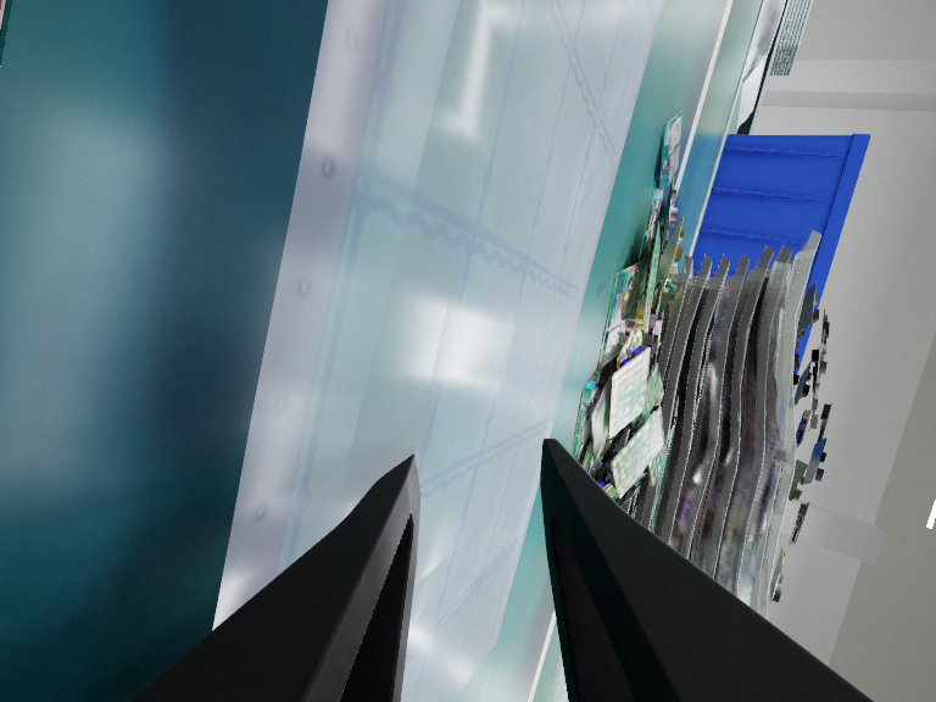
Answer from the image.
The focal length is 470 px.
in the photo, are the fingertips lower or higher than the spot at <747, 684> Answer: higher
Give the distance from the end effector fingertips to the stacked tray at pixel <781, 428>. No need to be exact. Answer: 0.42 meters
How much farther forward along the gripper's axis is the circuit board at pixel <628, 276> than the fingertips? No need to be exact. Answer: 0.19 meters
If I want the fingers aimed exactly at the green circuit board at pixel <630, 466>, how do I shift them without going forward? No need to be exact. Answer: 0.12 meters to the right and 0.18 meters down
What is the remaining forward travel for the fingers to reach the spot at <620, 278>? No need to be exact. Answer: 0.19 meters
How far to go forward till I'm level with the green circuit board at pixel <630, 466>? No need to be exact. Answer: 0.18 meters
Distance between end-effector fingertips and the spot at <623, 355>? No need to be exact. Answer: 0.23 meters
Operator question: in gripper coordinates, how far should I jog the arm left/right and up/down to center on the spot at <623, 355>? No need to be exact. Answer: 0.10 meters to the right and 0.09 meters down
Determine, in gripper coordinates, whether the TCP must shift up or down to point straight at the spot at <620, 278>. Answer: down
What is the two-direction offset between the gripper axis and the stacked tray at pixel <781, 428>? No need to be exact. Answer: 0.28 meters to the right and 0.20 meters down
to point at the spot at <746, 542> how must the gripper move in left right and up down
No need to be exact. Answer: 0.24 meters to the right and 0.28 meters down
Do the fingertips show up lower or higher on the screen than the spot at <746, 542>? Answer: higher
